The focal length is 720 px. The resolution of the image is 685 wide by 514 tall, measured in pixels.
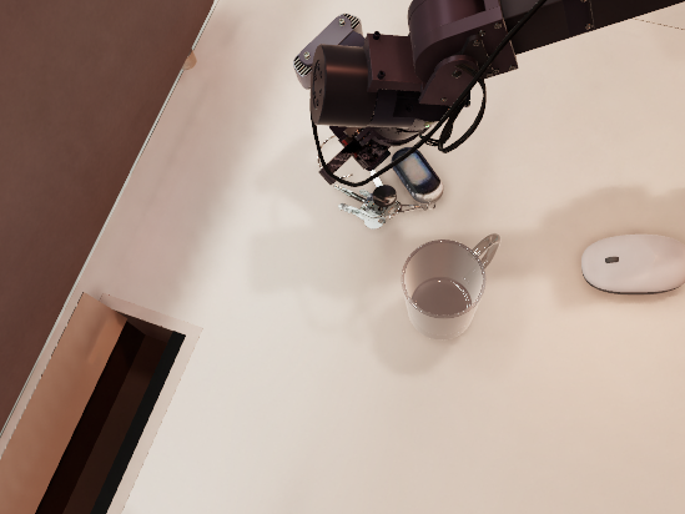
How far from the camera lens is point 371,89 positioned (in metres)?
0.55

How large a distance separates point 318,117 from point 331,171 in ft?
0.28

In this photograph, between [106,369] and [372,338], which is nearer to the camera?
[372,338]

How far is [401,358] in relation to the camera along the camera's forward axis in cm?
72.2

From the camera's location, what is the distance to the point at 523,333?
71.9cm

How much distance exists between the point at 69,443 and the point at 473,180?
1.712ft

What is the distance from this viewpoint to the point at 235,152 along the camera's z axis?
32.66 inches

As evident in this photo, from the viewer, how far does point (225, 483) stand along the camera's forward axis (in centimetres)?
69.5

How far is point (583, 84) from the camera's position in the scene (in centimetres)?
81.6

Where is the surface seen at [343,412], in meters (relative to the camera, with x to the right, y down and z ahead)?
(0.001, 0.153, 0.709)

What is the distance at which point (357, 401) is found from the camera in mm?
711

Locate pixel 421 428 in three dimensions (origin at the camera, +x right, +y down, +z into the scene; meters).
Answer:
(0.076, 0.166, 0.695)

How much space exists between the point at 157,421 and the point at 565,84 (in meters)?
0.57

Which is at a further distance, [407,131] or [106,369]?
[106,369]

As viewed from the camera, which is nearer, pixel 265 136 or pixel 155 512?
pixel 155 512

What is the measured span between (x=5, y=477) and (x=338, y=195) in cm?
43.8

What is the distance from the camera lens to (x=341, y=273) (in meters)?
0.76
